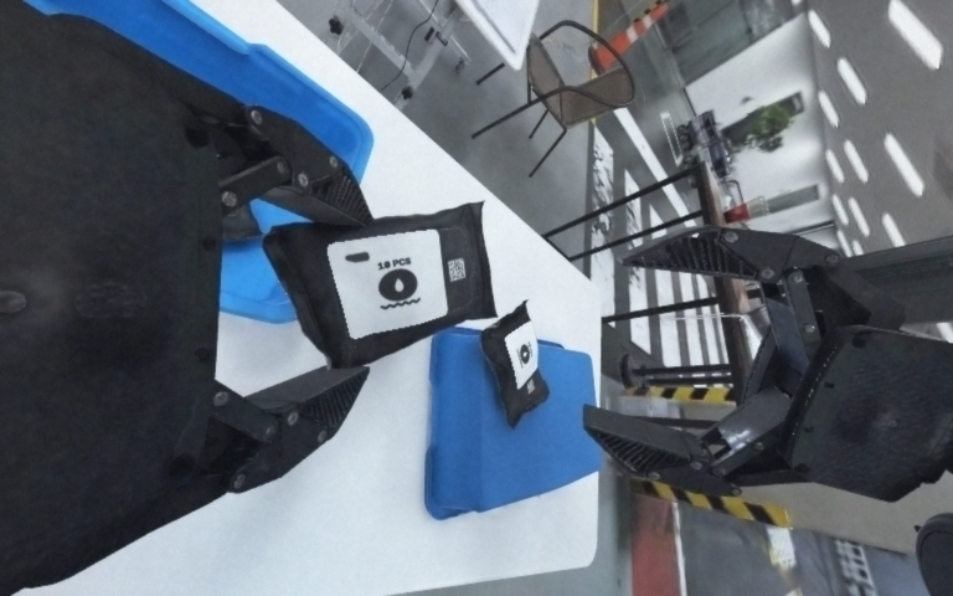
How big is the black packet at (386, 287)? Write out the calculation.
Real size: about 12.6 cm
Edge pixels: (290, 299), (491, 275)
Size in the image = sqrt((491 - 290)^2 + (299 - 275)^2) = 202 px
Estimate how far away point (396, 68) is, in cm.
152.3
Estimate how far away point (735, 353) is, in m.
0.979
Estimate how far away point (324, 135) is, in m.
0.329
